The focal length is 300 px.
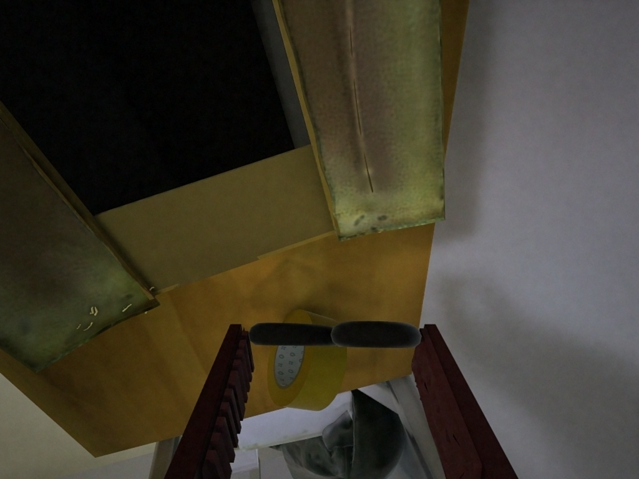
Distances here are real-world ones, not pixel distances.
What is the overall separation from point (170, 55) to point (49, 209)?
0.171m

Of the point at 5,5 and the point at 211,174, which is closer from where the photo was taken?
the point at 5,5

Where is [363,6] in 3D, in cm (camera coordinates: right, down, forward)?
(1.9, -10.1, 13.0)

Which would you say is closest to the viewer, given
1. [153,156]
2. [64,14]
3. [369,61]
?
[369,61]

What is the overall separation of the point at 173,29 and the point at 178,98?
0.051 metres

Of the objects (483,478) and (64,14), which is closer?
(483,478)

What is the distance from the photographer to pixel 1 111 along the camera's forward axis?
12.9cm

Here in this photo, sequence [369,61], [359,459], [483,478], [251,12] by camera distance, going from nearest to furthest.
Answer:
[483,478]
[369,61]
[251,12]
[359,459]

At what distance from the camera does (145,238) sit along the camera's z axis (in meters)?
0.175

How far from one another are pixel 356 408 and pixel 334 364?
1.241ft

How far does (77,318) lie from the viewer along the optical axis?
0.174 m

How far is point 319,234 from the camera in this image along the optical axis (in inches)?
7.87

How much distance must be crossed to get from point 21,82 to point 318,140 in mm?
147

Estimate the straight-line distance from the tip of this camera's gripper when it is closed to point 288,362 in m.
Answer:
0.355

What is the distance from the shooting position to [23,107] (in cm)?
14.1

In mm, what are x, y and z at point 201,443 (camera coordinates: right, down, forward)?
(-29, 50, 73)

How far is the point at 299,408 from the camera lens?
371 millimetres

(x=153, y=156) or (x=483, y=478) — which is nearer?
(x=483, y=478)

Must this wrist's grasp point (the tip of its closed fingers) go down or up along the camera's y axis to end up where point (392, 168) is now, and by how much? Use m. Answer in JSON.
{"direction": "up", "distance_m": 0.081}

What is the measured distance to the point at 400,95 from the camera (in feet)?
0.490

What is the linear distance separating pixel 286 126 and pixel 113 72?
0.486 feet

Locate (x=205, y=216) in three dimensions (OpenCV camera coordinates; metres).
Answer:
(-0.067, -0.014, 0.176)

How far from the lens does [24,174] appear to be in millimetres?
140

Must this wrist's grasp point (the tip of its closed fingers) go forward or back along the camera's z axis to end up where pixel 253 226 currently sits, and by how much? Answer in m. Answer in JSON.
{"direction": "forward", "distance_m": 0.074}

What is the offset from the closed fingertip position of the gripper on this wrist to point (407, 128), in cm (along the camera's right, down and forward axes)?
(4.2, -9.9, 4.7)

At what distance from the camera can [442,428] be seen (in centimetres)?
8.6

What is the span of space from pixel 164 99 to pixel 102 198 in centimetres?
13.3
